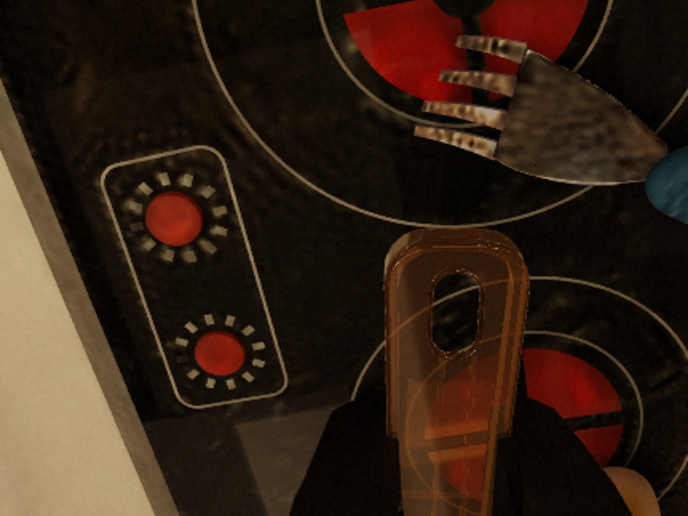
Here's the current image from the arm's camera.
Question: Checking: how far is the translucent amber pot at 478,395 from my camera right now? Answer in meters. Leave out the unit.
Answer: 0.132

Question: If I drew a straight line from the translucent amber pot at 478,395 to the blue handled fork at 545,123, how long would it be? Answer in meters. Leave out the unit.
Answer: 0.066

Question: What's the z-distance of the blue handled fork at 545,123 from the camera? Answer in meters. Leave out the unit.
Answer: 0.170

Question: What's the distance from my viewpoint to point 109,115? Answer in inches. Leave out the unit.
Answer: 6.9

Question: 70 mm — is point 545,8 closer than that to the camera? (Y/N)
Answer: N.

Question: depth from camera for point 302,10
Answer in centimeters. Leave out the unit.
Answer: 16.3

